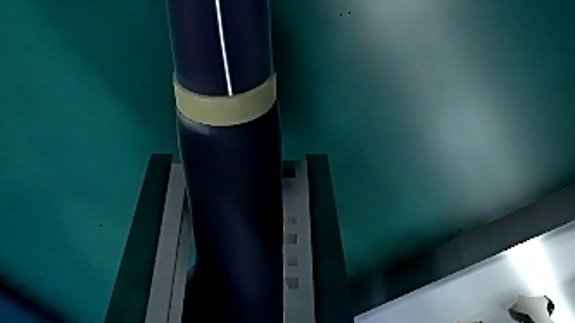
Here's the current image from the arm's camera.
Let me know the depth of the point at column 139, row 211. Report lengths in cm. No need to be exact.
Looking through the camera, the point at column 139, row 211 is about 11cm away.
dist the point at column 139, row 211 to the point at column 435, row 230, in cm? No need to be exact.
Taking depth into account, the point at column 139, row 211 and the point at column 435, row 230 are 7cm apart.
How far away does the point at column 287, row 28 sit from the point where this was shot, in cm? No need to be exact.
The point at column 287, row 28 lies at roughly 12cm from the camera.
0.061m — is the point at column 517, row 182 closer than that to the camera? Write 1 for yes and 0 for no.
0
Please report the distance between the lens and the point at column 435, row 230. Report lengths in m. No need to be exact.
Along the camera's viewing axis, the point at column 435, row 230 is 0.15m out.
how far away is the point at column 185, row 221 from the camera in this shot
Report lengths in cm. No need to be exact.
Measured from the camera, the point at column 185, row 221 is 11cm away.
